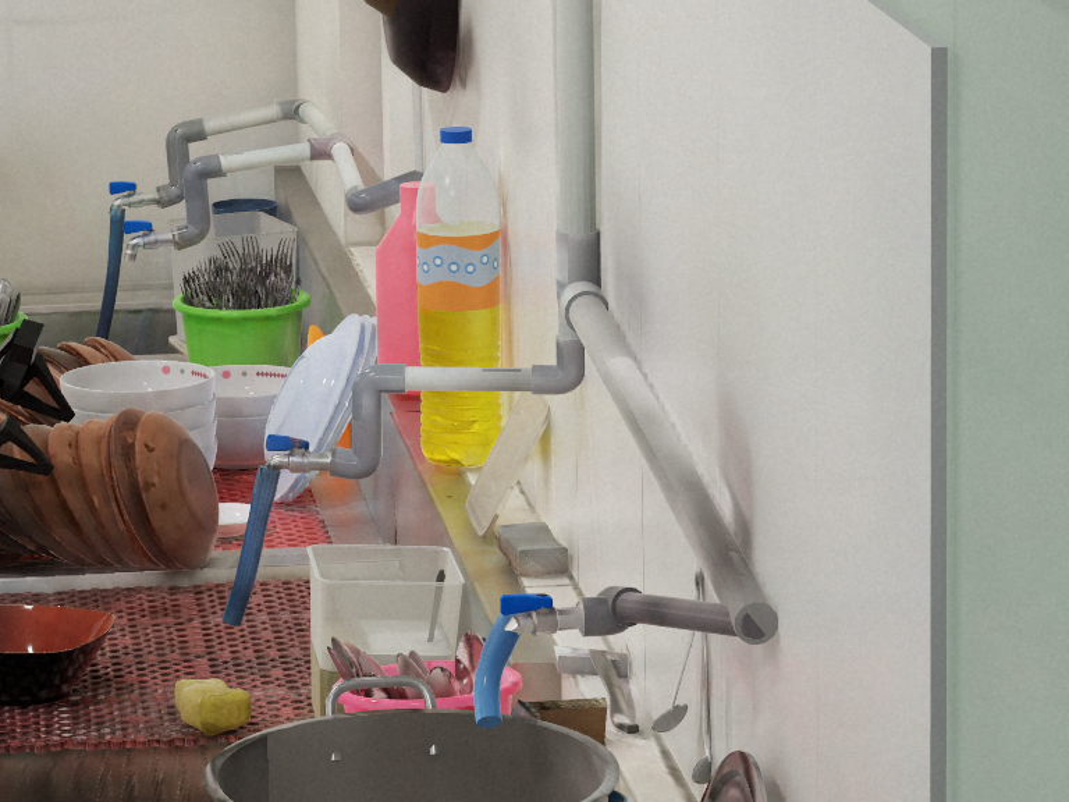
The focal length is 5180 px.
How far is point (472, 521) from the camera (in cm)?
495.9
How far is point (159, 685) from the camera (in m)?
5.04
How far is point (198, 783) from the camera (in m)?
4.89
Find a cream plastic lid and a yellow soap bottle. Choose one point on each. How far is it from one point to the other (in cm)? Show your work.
Cream plastic lid: pixel (494, 492), depth ≈ 492.7 cm
Yellow soap bottle: pixel (469, 312), depth ≈ 514.0 cm
Gap across the image ≈ 17.5 cm
Depth gap = 514.0 - 492.7 = 21.3 cm
Straight-line distance = √(gap across the image² + depth gap²) = √(17.5² + 21.3²) = 27.6 cm
